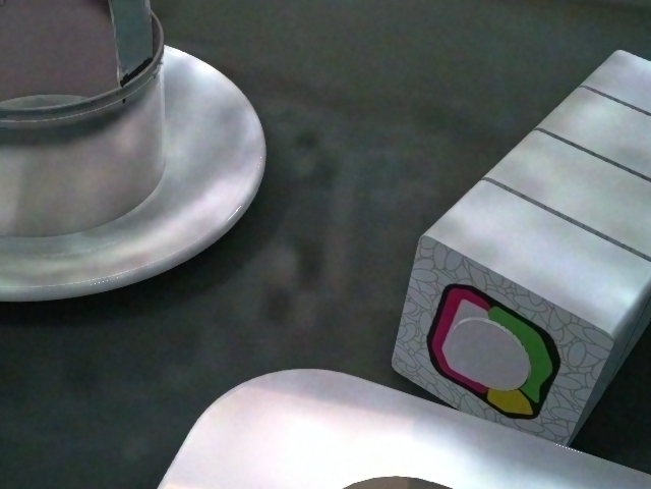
* **range to the white segmented block at 629,79:** 202 mm.
* **depth at the white segmented slab at 597,113:** 191 mm.
* **3D dist the white segmented block at 629,79 to the spot at 413,326:** 79 mm.
* **camera depth of the spot at 299,117:** 244 mm.
* **estimated depth of the spot at 413,326:** 171 mm.
